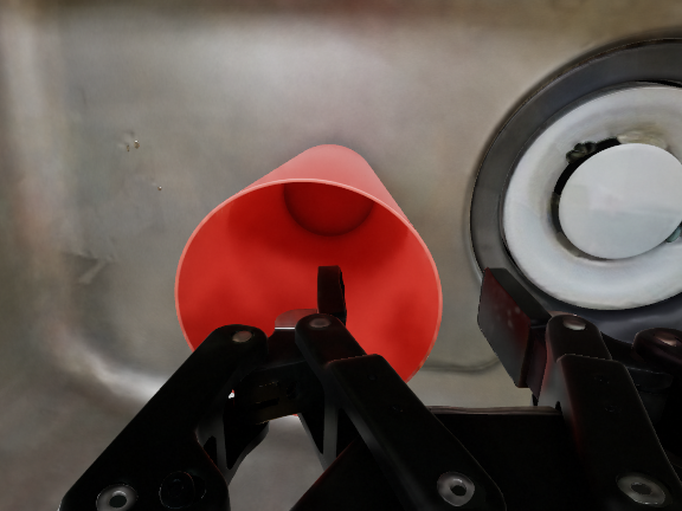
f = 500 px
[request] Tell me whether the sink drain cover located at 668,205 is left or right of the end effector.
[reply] Right.
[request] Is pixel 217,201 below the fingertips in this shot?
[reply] Nope.
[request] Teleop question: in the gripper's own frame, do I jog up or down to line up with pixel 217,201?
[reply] Down.
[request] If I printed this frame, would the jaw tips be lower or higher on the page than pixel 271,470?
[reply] Higher.
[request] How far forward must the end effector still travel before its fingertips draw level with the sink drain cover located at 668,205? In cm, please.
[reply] 14.2 cm.
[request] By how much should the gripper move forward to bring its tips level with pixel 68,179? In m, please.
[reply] 0.167 m.
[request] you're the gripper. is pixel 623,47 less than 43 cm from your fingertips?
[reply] Yep.
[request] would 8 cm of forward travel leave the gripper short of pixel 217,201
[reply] Yep.
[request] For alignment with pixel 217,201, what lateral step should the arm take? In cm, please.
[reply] 9.3 cm to the left.
